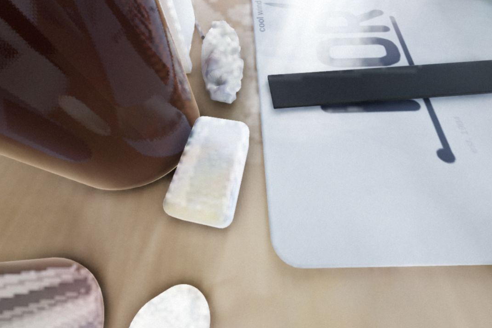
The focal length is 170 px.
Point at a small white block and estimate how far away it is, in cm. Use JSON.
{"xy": [223, 145], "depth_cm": 7.1}
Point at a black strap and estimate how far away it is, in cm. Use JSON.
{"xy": [421, 77], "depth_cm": 10.8}
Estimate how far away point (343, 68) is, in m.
0.12
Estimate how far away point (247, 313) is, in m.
0.07
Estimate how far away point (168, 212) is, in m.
0.06
